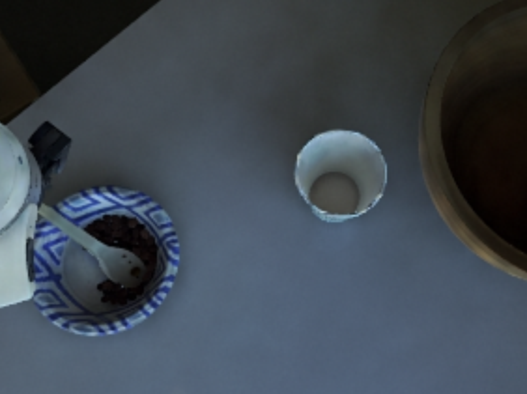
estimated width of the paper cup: 9.6cm.
